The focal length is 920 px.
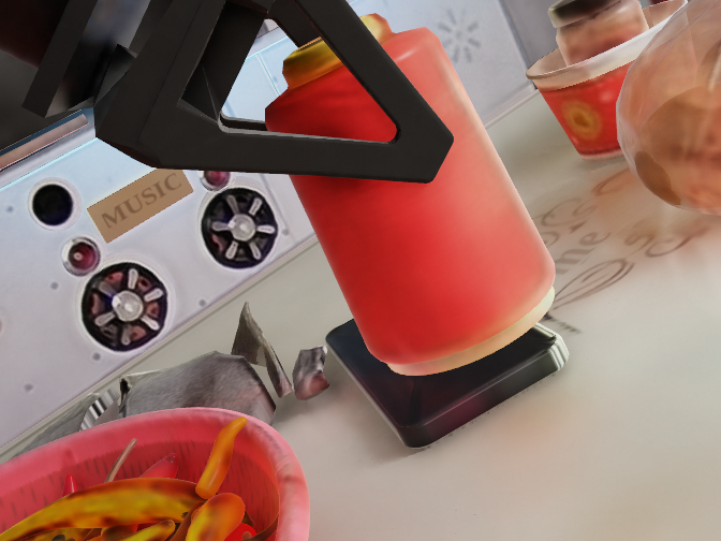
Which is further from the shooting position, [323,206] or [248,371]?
[248,371]

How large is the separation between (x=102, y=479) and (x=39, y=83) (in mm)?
286

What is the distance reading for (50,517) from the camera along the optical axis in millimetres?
356

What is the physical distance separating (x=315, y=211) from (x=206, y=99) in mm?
55

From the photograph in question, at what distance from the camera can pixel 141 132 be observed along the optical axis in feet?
0.71

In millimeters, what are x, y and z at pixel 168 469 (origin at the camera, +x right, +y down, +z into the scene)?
(-86, 90, 411)

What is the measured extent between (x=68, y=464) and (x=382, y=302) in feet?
0.86

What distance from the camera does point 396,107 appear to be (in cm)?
24.0

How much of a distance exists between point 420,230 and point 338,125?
1.44 inches

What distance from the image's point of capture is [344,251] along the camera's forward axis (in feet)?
0.87

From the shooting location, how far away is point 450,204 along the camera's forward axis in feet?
0.84

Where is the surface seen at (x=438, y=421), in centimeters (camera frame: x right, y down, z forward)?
(3.2, 6.2, 38.1)

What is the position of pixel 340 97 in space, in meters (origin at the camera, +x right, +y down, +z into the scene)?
(-0.005, -0.046, 0.246)

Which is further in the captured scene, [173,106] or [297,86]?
[297,86]

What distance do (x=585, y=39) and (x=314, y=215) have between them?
413 mm

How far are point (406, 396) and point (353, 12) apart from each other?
22.1 cm

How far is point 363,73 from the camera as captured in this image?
0.23 meters

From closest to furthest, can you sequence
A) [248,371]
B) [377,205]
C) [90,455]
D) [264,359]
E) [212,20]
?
[212,20], [377,205], [90,455], [248,371], [264,359]

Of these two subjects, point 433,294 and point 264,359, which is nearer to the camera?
point 433,294

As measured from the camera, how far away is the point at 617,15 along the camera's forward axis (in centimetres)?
61.5

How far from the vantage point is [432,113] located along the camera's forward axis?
0.800ft

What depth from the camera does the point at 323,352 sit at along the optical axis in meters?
0.49

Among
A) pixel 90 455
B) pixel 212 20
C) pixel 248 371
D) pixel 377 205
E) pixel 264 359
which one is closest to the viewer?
pixel 212 20
